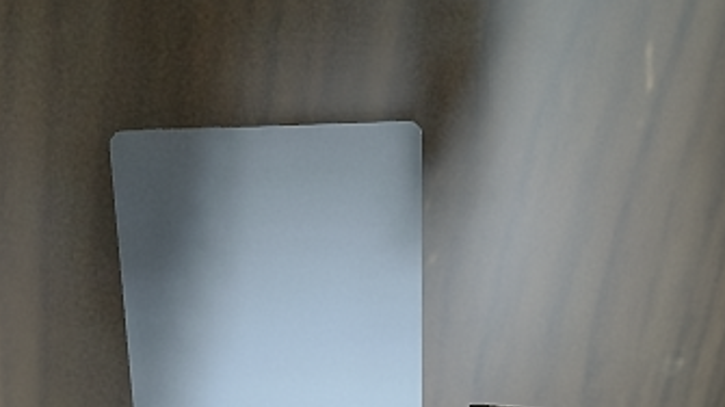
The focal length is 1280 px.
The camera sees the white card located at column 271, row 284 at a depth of 23.0 centimeters.
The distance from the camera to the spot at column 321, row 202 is 22.5 centimeters.
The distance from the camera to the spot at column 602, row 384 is 24.3 centimeters.
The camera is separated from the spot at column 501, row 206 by 23.0 centimeters.
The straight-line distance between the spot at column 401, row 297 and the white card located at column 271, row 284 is 2.4 centimeters.
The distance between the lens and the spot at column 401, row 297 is 23.2 centimeters.
